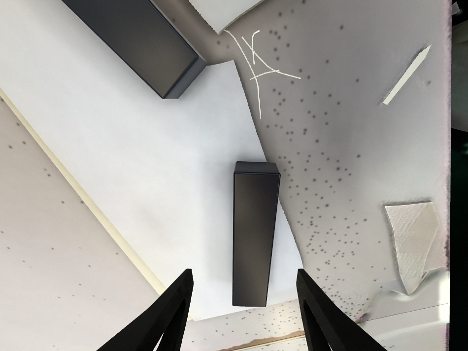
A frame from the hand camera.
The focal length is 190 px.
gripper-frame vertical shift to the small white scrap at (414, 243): Down: 4 cm
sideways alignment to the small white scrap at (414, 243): Right: 17 cm
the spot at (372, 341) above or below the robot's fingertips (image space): Below
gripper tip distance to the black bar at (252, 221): 4 cm
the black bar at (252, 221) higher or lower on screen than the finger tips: Higher
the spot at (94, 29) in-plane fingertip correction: Left: 8 cm / up: 14 cm
